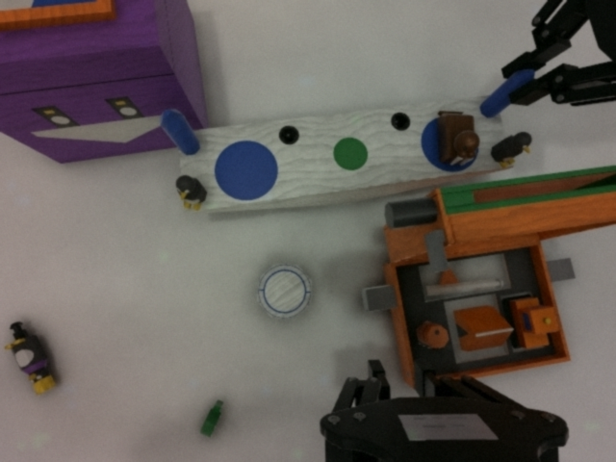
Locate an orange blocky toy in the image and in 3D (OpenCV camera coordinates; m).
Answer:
[517,309], at (0.153, 0.058, 0.239)

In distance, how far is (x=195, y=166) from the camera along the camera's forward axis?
217mm

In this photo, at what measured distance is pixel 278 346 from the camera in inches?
9.57

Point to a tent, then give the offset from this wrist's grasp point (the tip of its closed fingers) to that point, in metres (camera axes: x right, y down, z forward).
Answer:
[481, 329], offset (0.069, -0.014, 0.036)

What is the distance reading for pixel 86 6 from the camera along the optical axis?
15.1 cm

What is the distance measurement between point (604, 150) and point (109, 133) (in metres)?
0.402

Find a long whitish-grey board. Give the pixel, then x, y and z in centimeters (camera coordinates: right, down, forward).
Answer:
(310, 171), at (0.2, -4.0, 22.1)

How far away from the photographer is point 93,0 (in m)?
0.152

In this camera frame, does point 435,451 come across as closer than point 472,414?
Yes

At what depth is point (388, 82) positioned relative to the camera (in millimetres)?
284

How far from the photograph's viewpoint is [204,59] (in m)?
0.276

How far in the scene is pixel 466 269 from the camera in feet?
0.842

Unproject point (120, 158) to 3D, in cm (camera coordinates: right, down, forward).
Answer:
(-14.8, -5.7, 25.8)

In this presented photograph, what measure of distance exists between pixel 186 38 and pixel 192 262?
16.1 centimetres

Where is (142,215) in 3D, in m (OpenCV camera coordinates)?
(-0.128, -0.012, 0.252)

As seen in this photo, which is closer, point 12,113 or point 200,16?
point 12,113

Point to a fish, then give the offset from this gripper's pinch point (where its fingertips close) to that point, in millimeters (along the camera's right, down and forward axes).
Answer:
(213, 422), offset (-116, 47, 31)

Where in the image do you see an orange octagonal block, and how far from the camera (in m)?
(432, 336), 0.226 m

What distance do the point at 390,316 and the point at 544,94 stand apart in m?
0.178

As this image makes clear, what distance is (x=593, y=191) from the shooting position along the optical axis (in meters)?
0.161

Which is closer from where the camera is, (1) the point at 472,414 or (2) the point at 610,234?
(1) the point at 472,414

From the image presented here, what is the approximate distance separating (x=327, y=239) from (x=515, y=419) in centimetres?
16.3

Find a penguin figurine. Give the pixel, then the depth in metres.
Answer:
(21,350), 0.218 metres
